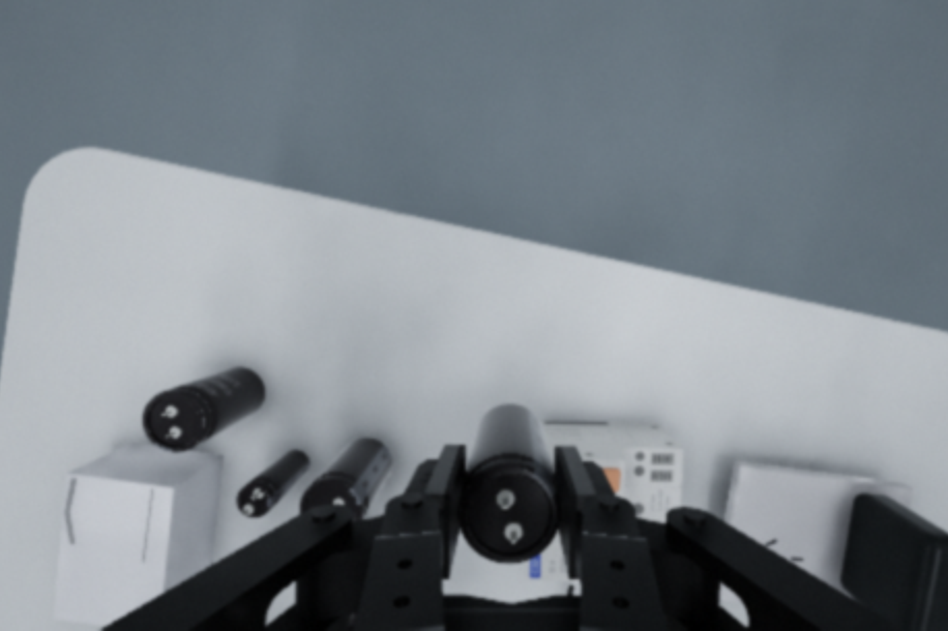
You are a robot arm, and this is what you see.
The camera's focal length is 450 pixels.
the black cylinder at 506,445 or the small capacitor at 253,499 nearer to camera black cylinder
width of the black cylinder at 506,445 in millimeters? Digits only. 27
